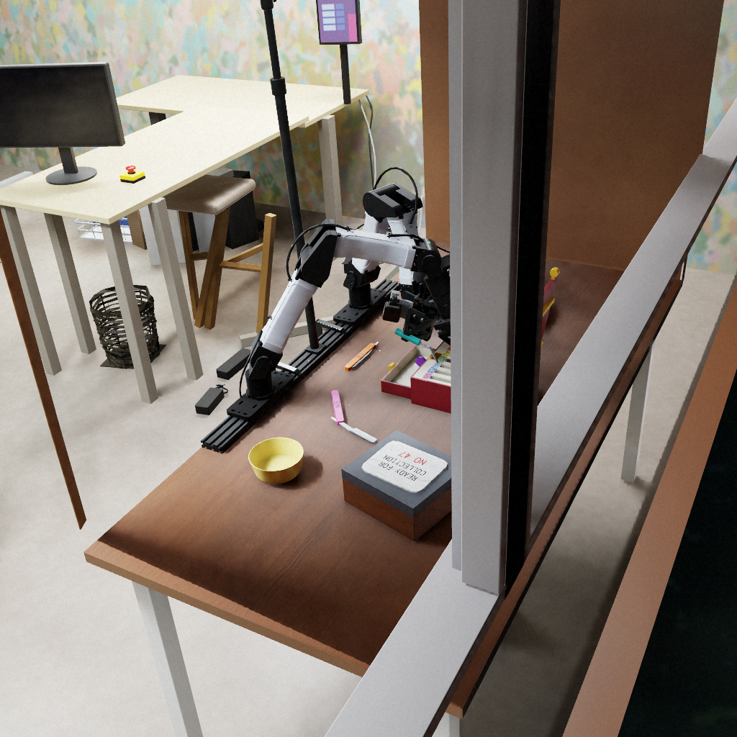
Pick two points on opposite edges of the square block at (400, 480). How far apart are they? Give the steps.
Real size ~ 18.8 cm
Opposite edges: (378, 520), (423, 443)
Size in the image = sqrt((423 - 378)**2 + (520 - 443)**2) = 89 px
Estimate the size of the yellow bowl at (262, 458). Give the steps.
Real size ~ 11.7 cm
Opposite edges: (249, 460), (302, 460)
Size in the image = 302 - 249 = 53 px
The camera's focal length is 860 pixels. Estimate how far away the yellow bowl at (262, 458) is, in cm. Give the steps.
Distance from the camera = focal length * real size / size in the image = 860 * 11.7 / 53 = 189.8 cm
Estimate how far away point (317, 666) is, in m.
2.324
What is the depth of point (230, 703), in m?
2.240
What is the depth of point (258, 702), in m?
2.239
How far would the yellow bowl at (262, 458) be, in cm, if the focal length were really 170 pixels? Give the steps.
Distance from the camera = focal length * real size / size in the image = 170 * 11.7 / 53 = 37.5 cm
